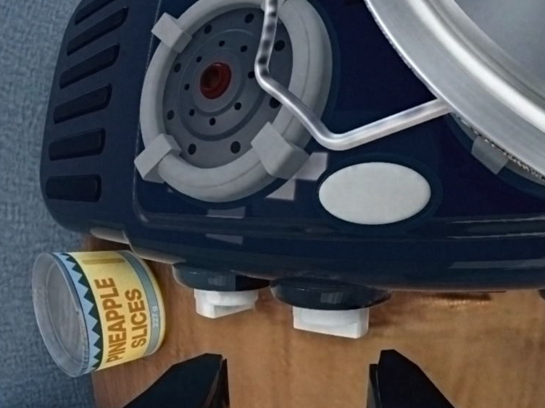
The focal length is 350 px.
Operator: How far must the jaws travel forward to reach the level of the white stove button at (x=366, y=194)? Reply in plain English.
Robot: Approximately 1.7 cm.
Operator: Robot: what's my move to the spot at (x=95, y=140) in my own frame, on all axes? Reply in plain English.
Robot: Estimate: 10.4 cm left, 6.3 cm up and 8.0 cm forward.
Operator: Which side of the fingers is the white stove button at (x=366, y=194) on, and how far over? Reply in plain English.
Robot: Just about 1.7 cm right.
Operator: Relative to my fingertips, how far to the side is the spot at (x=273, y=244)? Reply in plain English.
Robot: Estimate: 0.8 cm left.
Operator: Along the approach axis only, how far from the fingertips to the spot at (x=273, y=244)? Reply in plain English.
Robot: Approximately 3.2 cm.
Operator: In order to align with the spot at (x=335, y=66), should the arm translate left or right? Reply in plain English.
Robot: Pretty sure it's right.
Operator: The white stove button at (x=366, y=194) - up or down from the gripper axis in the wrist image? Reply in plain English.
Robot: In the picture, up.
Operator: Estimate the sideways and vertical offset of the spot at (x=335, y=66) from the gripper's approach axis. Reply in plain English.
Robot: Aligning the claw with the spot at (x=335, y=66) in the end effector's frame takes 1.0 cm right and 8.4 cm up.
